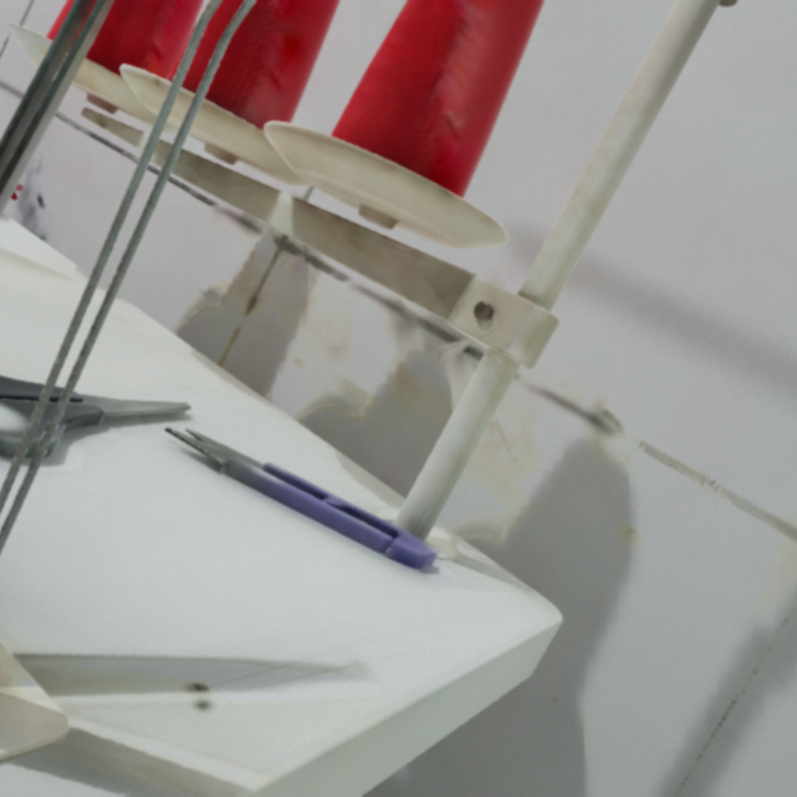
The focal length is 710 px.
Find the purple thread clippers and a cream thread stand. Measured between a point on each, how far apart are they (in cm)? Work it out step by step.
Purple thread clippers: at (238, 469), depth ≈ 26.6 cm
Cream thread stand: at (529, 317), depth ≈ 28.8 cm
Difference across the image ≈ 12.6 cm
Depth difference = 28.8 - 26.6 = 2.2 cm
Straight-line distance = sqrt(difference across the image^2 + depth difference^2) = sqrt(12.6^2 + 2.2^2) = 12.8 cm
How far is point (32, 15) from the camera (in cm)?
74.0
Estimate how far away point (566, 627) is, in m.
0.453
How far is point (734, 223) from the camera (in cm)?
44.3
